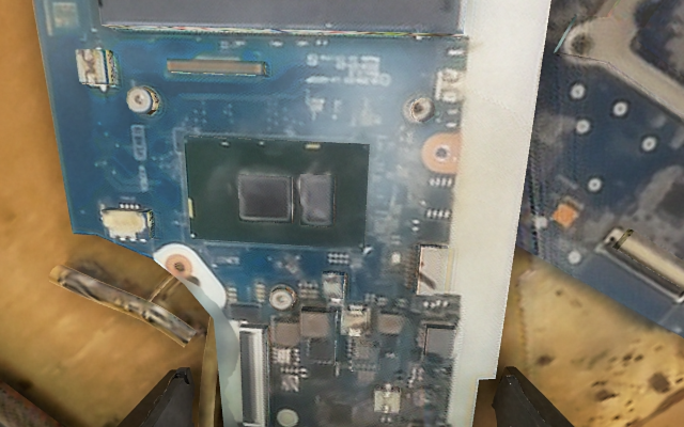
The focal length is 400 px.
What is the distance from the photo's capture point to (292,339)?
10.4cm

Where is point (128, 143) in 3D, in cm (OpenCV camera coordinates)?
(-5.0, -1.6, 9.3)

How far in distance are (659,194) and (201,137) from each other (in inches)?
4.14

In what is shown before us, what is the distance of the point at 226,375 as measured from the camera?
0.356 ft

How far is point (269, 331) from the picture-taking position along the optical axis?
0.104 meters

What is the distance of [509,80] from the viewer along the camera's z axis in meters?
0.083

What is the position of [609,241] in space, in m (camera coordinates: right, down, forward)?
(0.063, 0.007, 0.094)

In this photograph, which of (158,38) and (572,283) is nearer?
(158,38)

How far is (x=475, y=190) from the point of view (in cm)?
9.0

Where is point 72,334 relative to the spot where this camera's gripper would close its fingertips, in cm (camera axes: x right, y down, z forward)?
(-7.6, -1.3, 0.1)

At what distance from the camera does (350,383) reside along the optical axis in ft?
0.348

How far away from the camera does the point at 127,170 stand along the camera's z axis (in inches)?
3.74

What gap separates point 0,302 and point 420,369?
0.115m

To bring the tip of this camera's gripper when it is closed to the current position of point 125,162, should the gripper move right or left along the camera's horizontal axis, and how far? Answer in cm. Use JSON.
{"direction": "left", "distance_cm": 5.2}

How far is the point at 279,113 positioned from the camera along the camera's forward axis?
89 mm

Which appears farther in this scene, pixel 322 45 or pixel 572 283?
pixel 572 283

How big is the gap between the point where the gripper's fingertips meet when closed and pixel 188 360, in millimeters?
44

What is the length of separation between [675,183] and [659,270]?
0.020 m

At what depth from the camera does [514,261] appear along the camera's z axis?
0.106 metres

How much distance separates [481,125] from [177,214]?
0.073 m

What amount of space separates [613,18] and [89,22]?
11.1cm

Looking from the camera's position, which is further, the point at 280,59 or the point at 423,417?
the point at 423,417

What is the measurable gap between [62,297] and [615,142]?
0.472 ft

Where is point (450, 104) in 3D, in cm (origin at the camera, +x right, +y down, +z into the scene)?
(2.3, -2.3, 8.6)
